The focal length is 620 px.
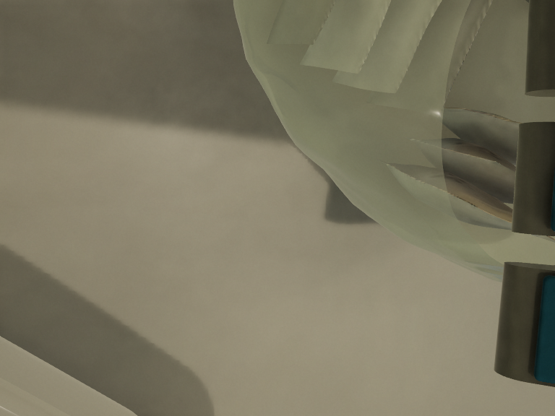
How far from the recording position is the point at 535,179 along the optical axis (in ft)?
0.439

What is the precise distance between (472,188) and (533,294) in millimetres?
70

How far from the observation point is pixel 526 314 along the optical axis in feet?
0.434

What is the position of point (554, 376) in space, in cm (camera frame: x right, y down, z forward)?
(5.7, 3.5, 12.8)

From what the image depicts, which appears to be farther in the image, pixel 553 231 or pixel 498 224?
pixel 498 224

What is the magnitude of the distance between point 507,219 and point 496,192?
0.029 metres

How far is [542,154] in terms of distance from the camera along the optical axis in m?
0.133

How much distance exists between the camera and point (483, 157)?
0.188m

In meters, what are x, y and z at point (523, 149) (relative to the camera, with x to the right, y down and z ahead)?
(0.054, -0.013, 0.137)

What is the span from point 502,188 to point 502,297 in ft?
0.221

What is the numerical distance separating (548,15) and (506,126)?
50 mm

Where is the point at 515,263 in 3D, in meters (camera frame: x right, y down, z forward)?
(0.053, 0.012, 0.139)

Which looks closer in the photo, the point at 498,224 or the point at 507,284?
the point at 507,284

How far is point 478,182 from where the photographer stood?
0.658 feet

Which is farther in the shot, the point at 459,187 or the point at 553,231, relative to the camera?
the point at 459,187

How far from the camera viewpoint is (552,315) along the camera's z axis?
0.128 metres

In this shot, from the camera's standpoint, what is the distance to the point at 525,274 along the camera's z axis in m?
0.133

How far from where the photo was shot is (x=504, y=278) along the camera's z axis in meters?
0.138

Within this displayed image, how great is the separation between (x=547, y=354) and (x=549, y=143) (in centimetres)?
4.4

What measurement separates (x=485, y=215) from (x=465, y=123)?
36 millimetres

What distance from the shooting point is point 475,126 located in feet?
0.643
